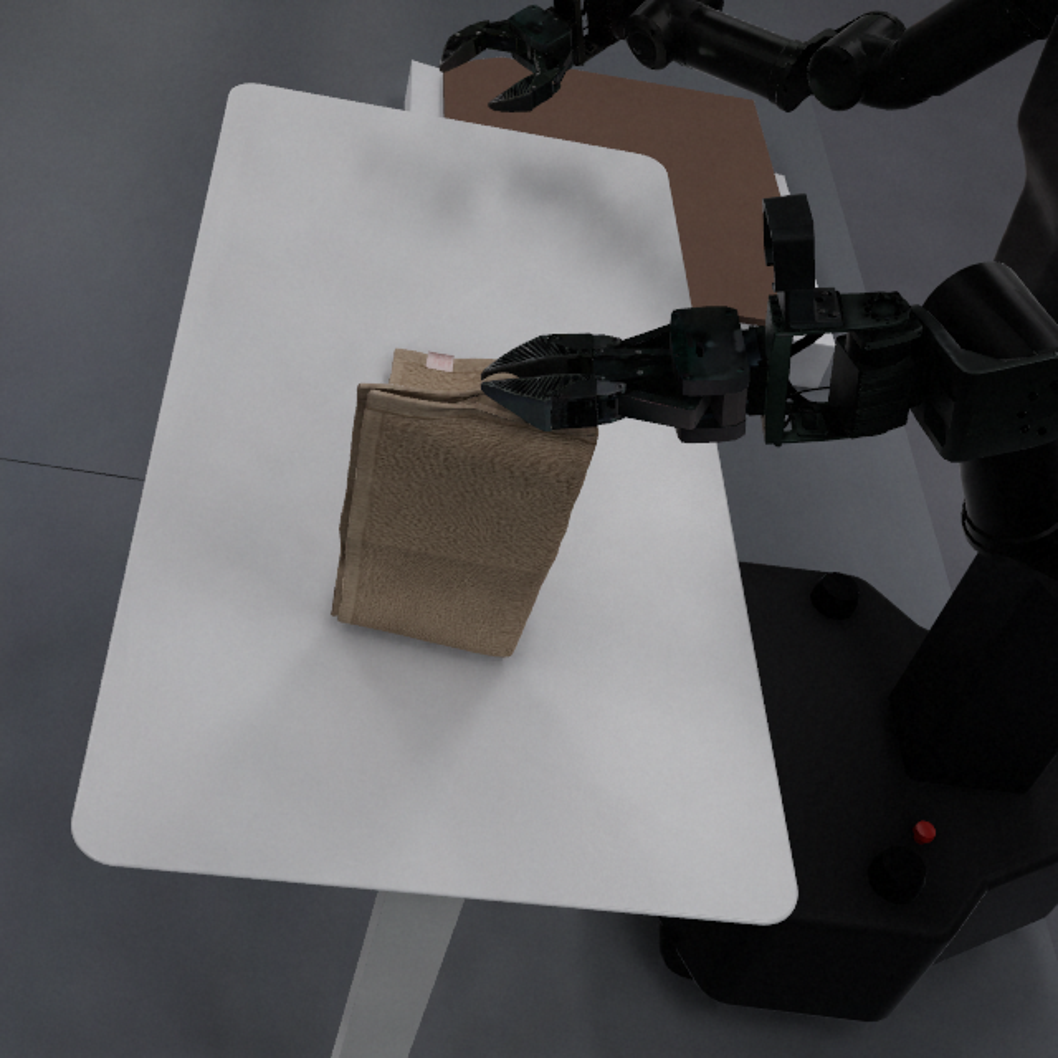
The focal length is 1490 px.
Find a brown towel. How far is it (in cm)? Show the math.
Location: (445, 488)
Edge pixels: (347, 474), (568, 525)
Apparent span = √((568 − 347)² + (525 − 474)²) = 227 px
Actual span ≈ 16.8 cm
Distance from the camera = focal length × actual span / apparent span = 1490 × 16.8 / 227 = 110.3 cm
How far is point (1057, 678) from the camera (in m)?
1.85
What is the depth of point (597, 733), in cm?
133.0
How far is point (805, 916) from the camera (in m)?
1.81
